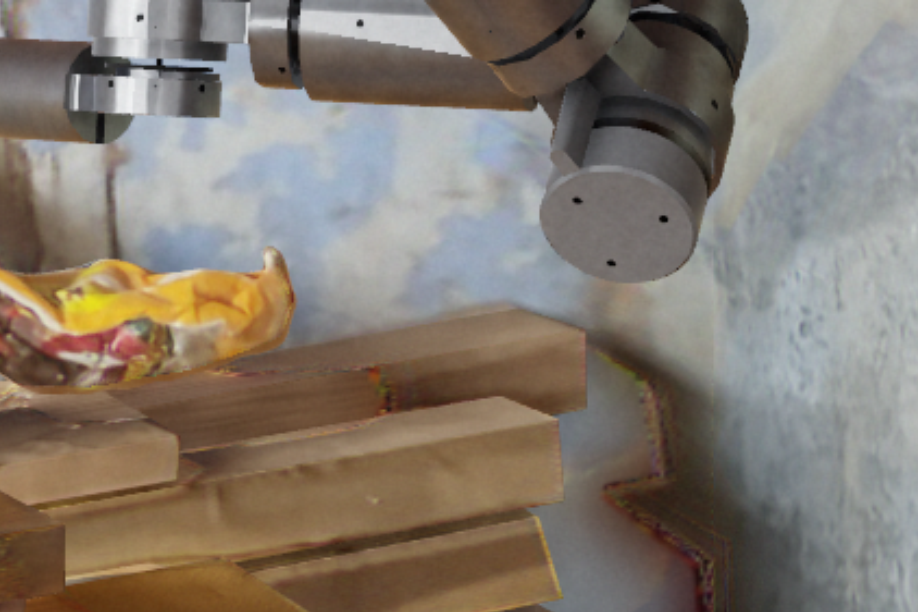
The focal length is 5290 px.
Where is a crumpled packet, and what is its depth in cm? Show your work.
Location: (61, 314)
Opposite edges: (125, 261), (133, 387)
Apparent span = √((133 − 125)² + (387 − 261)²) = 126 px
Physical span ≈ 9.3 cm
Distance = focal length × physical span ÷ apparent span = 5290 × 9.3 ÷ 126 = 390.5 cm
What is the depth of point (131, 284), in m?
3.892
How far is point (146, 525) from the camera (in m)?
3.931
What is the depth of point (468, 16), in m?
2.396
